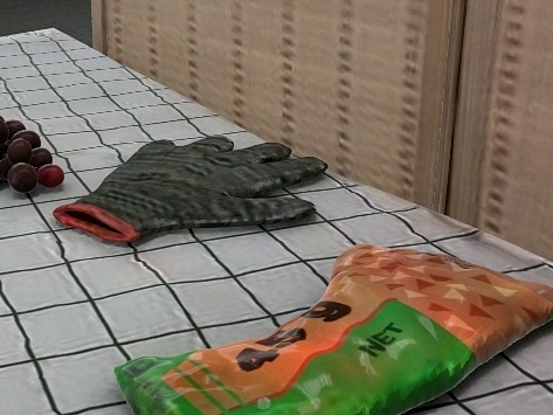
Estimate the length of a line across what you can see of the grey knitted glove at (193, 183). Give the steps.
Real size ~ 15.9 cm
Edges: (79, 198), (327, 167)
Size in the image = sqrt((327 - 79)**2 + (198 - 167)**2) = 250 px
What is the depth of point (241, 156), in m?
0.649
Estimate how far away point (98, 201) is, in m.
0.582
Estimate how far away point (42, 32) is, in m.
1.105
